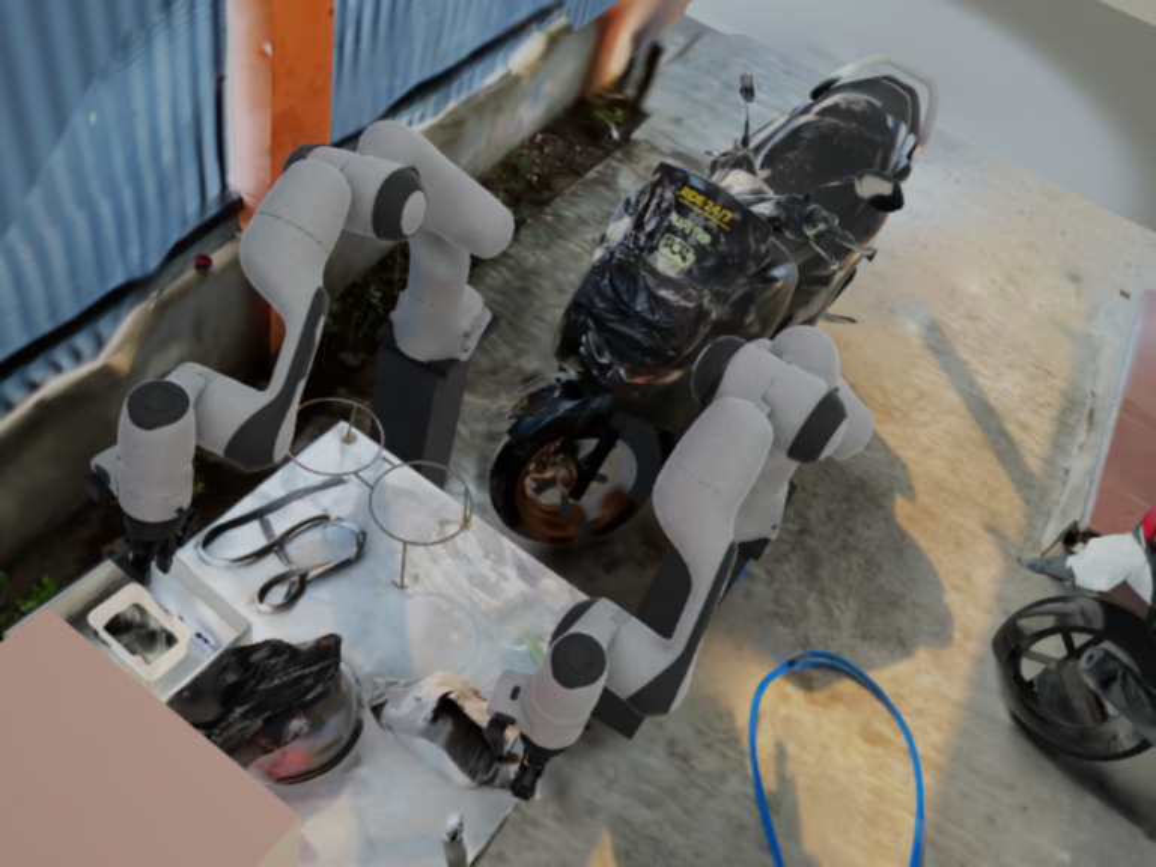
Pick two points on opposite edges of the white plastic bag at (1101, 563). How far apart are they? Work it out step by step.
Actual span ≈ 18.1 cm
Edge pixels: (1068, 589), (1123, 547)
Apparent span = √((1123 - 1068)² + (589 - 547)²) = 69 px
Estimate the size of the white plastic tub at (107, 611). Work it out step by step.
Actual span ≈ 13.6 cm
Edge pixels: (110, 597), (176, 663)
Apparent span = √((176 - 110)² + (663 - 597)²) = 93 px
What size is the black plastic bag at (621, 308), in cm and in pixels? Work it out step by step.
Actual span ≈ 29.2 cm
Edge pixels: (579, 286), (693, 347)
Apparent span = √((693 - 579)² + (347 - 286)²) = 129 px
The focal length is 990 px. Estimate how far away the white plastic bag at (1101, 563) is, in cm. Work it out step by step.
Distance from the camera = focal length × actual span / apparent span = 990 × 18.1 / 69 = 259.7 cm
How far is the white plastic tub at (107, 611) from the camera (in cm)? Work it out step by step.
Distance from the camera = focal length × actual span / apparent span = 990 × 13.6 / 93 = 144.8 cm
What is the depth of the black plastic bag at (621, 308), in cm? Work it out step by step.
Distance from the camera = focal length × actual span / apparent span = 990 × 29.2 / 129 = 224.1 cm
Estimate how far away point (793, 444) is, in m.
1.29
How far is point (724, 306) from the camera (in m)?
2.20
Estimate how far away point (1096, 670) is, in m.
2.38
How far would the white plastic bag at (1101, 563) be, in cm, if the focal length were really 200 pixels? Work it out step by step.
Distance from the camera = focal length × actual span / apparent span = 200 × 18.1 / 69 = 52.5 cm
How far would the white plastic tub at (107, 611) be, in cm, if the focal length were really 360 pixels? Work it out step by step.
Distance from the camera = focal length × actual span / apparent span = 360 × 13.6 / 93 = 52.6 cm
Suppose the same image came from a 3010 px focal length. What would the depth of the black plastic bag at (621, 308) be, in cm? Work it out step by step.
Distance from the camera = focal length × actual span / apparent span = 3010 × 29.2 / 129 = 681.3 cm
